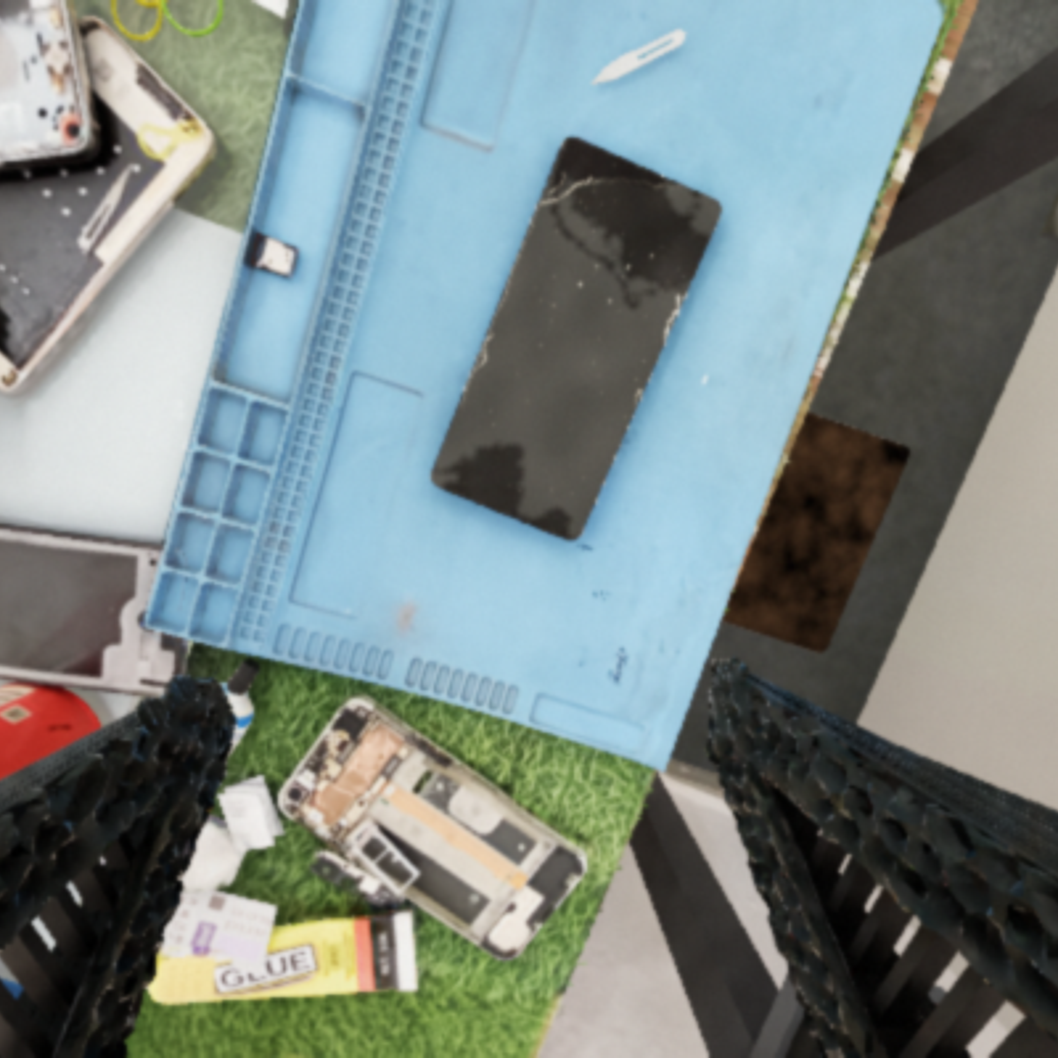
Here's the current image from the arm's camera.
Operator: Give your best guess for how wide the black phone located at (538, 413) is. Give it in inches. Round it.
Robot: 3
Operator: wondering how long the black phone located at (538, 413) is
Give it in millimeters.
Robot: 158
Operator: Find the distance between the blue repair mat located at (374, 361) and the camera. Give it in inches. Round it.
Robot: 9
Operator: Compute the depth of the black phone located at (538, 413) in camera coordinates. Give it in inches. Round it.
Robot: 9
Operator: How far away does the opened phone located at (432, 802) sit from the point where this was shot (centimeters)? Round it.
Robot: 25
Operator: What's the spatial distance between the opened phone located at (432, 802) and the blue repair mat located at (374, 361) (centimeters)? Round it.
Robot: 21
